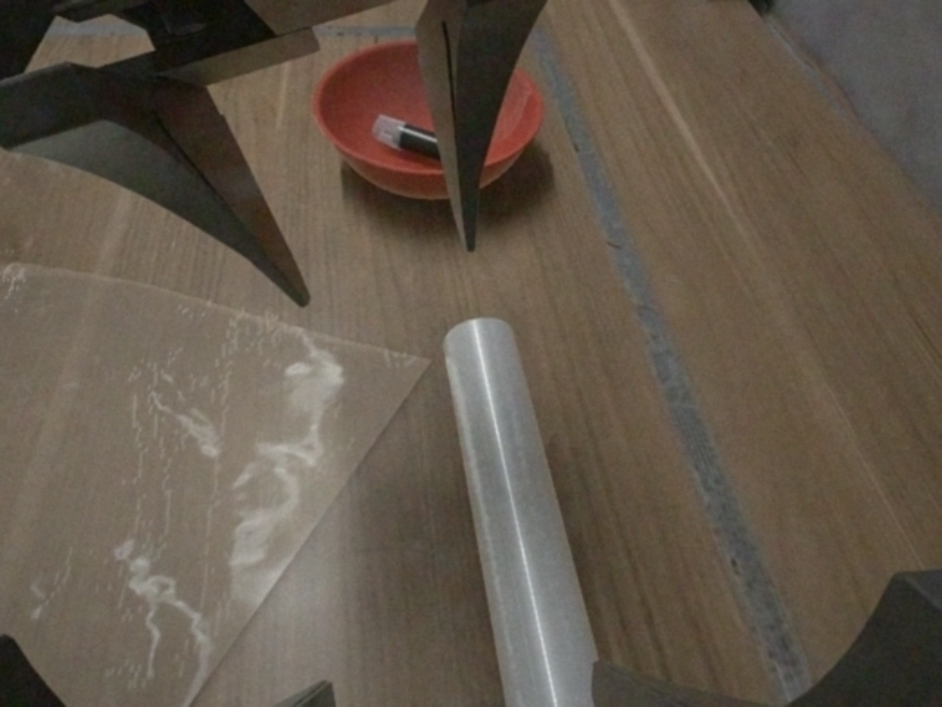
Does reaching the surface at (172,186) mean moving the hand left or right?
left
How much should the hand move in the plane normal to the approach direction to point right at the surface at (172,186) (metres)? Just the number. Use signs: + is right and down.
-0.071, -0.117
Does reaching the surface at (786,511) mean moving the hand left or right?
right
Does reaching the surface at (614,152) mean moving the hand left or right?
right
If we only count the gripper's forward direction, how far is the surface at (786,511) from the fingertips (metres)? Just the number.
0.141
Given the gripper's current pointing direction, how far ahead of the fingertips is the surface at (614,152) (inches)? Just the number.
15.3
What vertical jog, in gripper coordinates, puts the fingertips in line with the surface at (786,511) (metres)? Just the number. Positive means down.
0.060
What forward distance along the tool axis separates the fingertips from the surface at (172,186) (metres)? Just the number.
0.052
